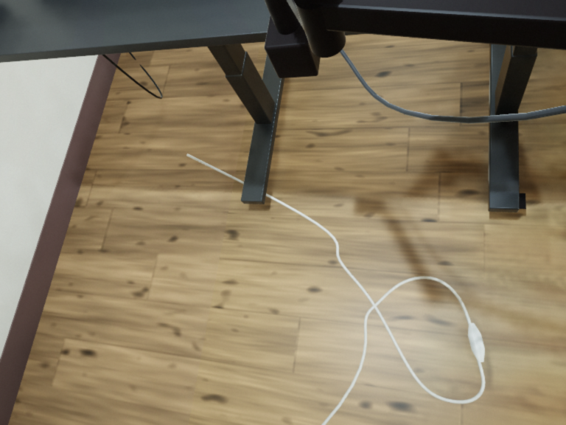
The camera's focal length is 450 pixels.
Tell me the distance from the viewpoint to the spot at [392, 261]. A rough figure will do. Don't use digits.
four feet

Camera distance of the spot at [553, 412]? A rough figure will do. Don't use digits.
three feet

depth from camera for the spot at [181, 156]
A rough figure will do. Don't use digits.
five feet

